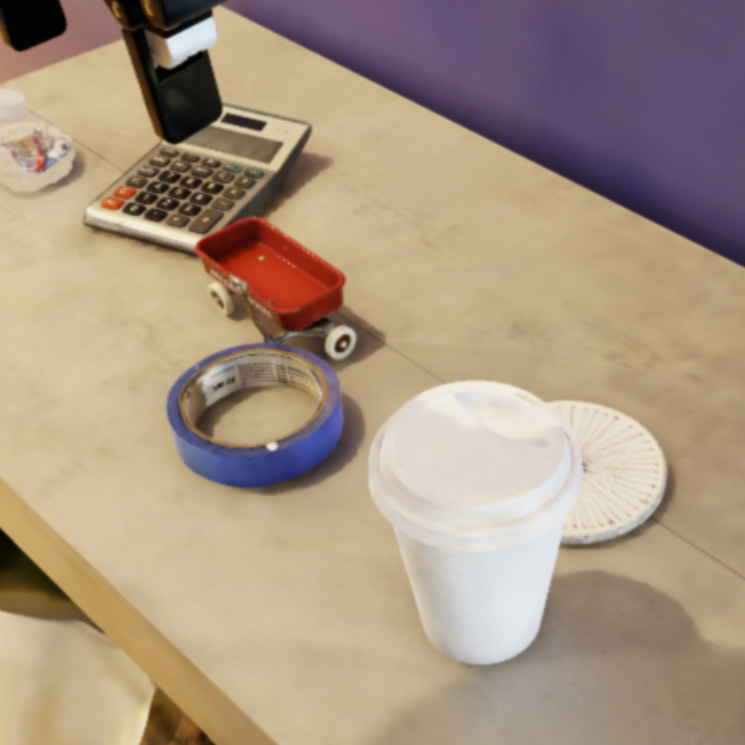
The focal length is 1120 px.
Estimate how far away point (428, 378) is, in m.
0.666
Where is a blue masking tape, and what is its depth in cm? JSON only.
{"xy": [230, 362], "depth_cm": 64.1}
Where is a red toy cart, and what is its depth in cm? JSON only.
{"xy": [238, 251], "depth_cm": 71.0}
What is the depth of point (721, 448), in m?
0.628
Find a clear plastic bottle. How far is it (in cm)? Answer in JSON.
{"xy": [41, 150], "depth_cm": 78.4}
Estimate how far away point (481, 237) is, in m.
0.767
